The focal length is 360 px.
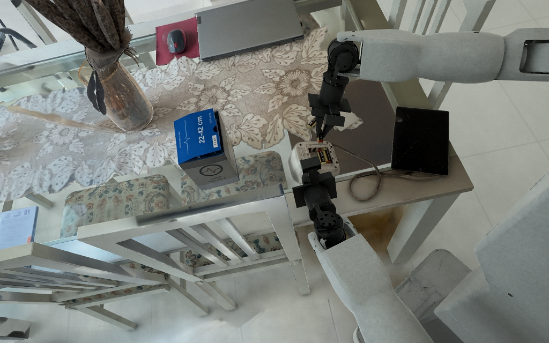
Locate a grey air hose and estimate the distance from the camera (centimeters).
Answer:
(413,177), 94.6 centimeters

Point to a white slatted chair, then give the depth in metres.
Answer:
[273, 252], 1.133 metres

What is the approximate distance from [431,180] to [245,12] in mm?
902

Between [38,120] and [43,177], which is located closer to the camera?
[43,177]

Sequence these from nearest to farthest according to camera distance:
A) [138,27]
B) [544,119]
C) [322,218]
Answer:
[322,218], [138,27], [544,119]

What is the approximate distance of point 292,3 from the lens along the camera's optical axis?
132.5cm

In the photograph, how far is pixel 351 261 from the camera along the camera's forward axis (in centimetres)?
67.5

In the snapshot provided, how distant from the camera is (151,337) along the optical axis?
1.626 metres

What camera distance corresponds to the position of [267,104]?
1.134 metres

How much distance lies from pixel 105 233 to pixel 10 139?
32.92 inches

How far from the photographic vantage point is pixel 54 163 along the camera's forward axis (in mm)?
1135

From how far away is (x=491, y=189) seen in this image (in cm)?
174.0

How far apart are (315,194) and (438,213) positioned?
51.6 cm

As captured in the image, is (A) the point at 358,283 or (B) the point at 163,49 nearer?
(A) the point at 358,283

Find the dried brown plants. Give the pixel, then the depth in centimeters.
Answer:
(103, 46), 86.1 centimeters

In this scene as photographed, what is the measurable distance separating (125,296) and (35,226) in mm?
396

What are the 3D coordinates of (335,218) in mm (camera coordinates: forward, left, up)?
(735, -126, -98)

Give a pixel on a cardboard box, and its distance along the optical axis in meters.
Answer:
[209,147], 0.863 meters

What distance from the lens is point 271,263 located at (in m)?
1.232

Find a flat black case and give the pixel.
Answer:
(417, 128)

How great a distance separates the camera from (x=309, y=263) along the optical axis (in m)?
1.688

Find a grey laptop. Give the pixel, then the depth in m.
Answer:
[261, 17], 1.311 m

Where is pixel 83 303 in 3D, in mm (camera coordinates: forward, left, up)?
(1255, 672, -462)
